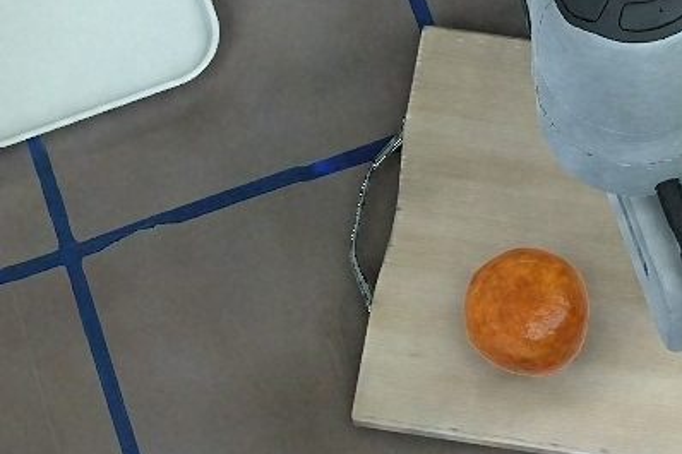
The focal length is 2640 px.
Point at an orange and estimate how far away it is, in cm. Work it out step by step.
Position in the image: (523, 286)
Edges: (526, 246), (526, 375)
Span in pixels = 375 − 246 = 129 px
Real span ≈ 7.1 cm
Depth = focal length × real span ÷ span in pixels = 2640 × 7.1 ÷ 129 = 145.3 cm
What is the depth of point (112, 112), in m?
1.562
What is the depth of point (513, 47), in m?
1.554
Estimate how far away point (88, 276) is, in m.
1.530
